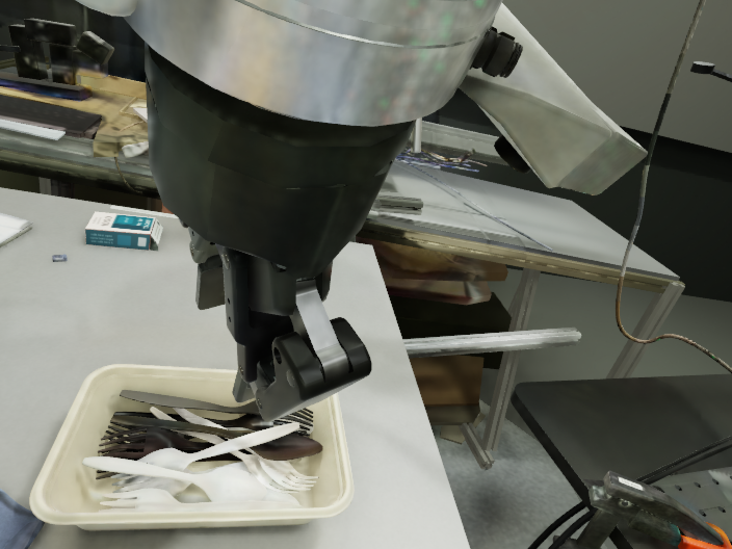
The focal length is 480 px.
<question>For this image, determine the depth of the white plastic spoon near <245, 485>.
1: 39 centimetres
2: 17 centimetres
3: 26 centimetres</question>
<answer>1</answer>
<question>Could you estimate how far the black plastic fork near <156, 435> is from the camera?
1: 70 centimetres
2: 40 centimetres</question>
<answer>2</answer>
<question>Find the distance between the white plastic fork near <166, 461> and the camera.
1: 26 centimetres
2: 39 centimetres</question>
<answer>2</answer>
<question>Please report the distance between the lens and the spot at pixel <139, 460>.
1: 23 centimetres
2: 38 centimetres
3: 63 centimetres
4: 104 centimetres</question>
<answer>2</answer>
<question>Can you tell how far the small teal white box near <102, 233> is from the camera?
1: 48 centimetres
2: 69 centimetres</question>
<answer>2</answer>
